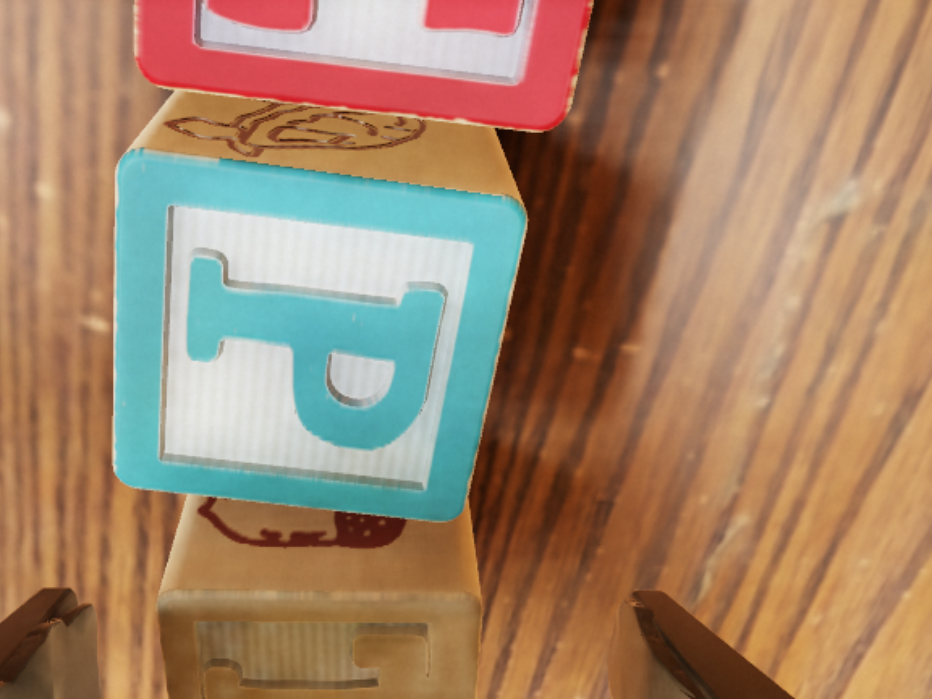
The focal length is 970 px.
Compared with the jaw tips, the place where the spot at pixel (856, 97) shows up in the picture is higher.
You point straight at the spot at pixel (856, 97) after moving 0.05 metres right and 0.05 metres up.
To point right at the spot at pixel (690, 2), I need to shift 0.03 metres right and 0.06 metres up.
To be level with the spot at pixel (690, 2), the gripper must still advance 0.02 metres.
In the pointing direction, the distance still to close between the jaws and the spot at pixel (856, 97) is 0.02 metres.
